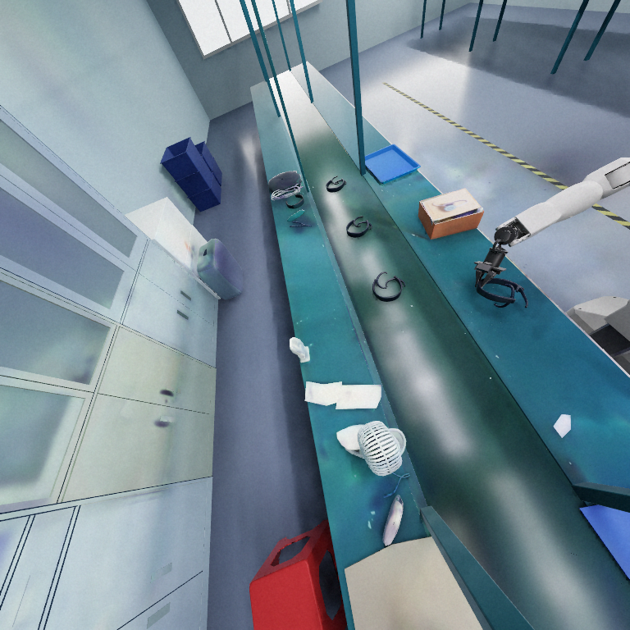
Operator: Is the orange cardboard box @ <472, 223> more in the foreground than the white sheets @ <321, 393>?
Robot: no
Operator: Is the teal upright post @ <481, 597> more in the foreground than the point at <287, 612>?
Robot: yes
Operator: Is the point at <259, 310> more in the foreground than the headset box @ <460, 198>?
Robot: no
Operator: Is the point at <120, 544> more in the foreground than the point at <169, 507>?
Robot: yes
